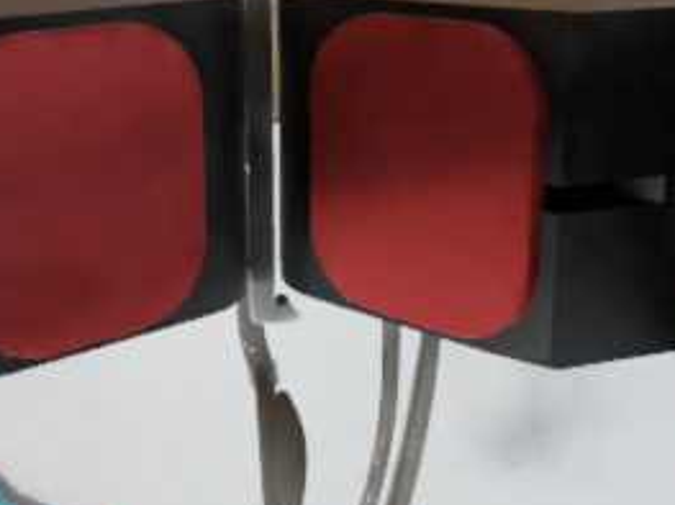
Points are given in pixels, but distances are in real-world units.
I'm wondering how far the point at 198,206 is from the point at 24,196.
2.2 cm
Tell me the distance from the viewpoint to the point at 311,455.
33.1 cm
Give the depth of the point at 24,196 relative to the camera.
11.2 cm
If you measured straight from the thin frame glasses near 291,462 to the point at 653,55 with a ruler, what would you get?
8.4 cm
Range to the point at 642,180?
12.1 cm
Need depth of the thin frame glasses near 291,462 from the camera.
16.9 cm
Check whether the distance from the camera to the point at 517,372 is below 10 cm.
no
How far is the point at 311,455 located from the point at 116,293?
21.6 cm
